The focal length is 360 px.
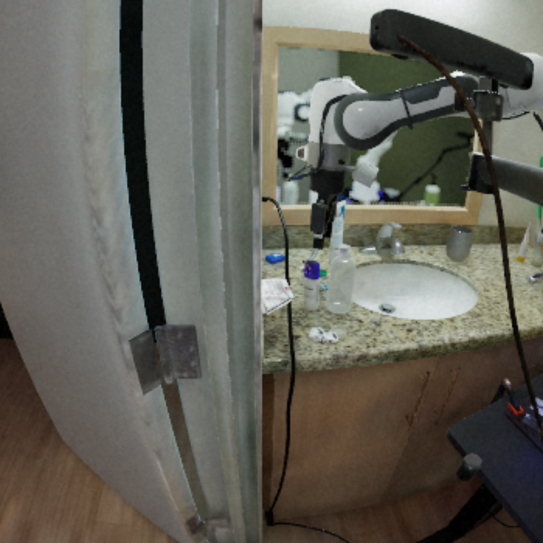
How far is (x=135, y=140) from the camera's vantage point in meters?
1.54

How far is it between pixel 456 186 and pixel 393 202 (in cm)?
26.4

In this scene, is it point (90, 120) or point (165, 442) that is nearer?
point (90, 120)

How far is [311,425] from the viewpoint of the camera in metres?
0.83

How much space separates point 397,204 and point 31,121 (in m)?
1.08

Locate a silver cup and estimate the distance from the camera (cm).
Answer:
(458, 239), 106.1 cm

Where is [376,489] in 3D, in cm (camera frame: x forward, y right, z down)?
(104.3, 35.7, 74.5)

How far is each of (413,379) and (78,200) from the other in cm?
79.5

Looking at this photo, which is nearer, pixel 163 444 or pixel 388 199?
pixel 163 444

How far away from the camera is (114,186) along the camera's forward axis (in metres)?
0.43

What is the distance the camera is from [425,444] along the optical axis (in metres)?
0.95

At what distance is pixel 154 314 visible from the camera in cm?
196.3

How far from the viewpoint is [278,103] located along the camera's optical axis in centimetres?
98.8

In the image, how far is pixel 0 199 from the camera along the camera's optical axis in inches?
25.61

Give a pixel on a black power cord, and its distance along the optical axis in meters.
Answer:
[276,303], 0.717 meters

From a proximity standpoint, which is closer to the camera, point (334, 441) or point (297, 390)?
point (297, 390)

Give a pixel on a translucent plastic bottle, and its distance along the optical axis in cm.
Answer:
(338, 284), 79.7 cm

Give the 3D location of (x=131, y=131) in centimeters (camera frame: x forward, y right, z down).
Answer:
(151.3, -65.8, -65.5)

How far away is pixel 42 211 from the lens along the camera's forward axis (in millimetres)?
526

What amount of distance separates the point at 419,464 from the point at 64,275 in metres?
1.15

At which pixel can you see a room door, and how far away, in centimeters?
(27, 182), 53.0 centimeters
